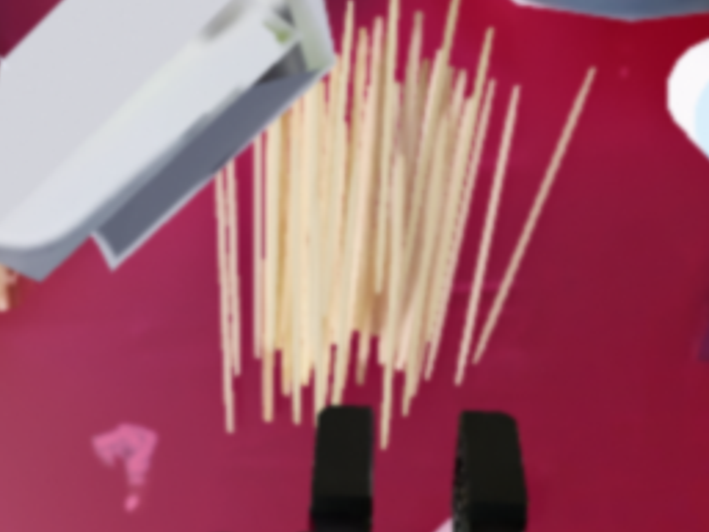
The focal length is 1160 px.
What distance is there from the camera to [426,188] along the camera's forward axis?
0.232 meters

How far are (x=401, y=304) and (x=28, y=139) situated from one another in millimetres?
130

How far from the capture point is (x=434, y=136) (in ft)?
0.747

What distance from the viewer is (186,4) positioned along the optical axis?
0.368ft

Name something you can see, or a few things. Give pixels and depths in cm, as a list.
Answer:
- white carton [142,20]: 11.6 cm

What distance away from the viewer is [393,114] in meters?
0.225

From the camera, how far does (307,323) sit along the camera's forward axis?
0.796 ft

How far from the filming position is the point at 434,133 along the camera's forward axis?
0.747 ft

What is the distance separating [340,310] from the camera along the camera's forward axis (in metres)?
0.237

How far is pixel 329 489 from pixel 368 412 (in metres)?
0.016

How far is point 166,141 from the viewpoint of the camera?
115 millimetres

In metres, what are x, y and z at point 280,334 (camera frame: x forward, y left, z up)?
(0.244, 0.015, -0.014)

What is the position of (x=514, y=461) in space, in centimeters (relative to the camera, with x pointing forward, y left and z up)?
(15.6, -2.1, -2.6)
